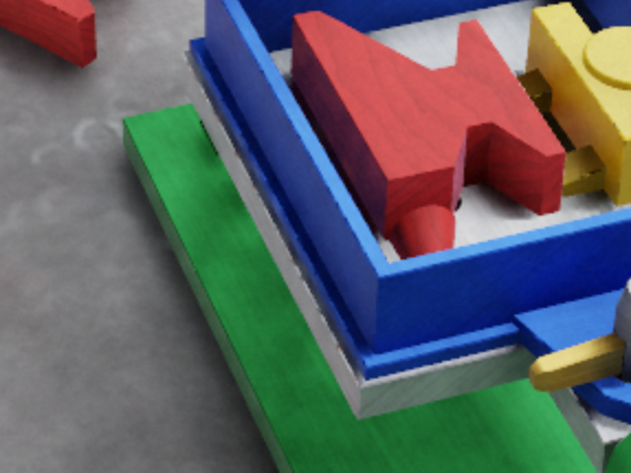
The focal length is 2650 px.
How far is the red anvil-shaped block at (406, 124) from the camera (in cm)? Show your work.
Physical size ≈ 4.6 cm
Opposite edges: (341, 161), (510, 66)
Size in pixels = √((510 − 341)² + (161 − 66)²) = 194 px
Depth = focal length × physical size ÷ size in pixels = 2650 × 4.6 ÷ 194 = 62.8 cm
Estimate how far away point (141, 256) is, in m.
0.722
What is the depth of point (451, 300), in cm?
55.9
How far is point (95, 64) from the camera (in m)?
0.791
